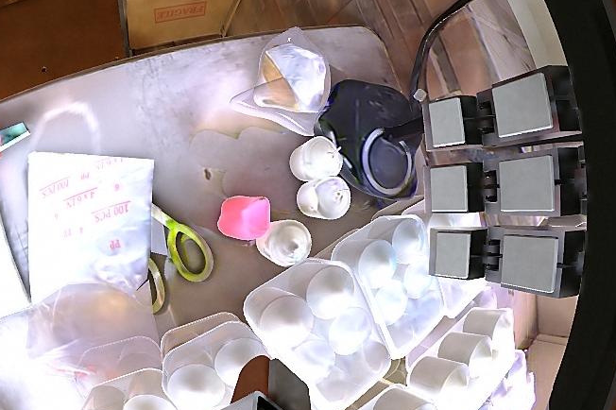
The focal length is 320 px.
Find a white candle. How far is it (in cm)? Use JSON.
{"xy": [308, 156], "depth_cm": 27.1}
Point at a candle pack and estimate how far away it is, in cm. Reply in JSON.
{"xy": [458, 364], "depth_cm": 19.0}
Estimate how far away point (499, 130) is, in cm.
13.9
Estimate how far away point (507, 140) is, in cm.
13.6
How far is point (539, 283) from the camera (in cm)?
11.1
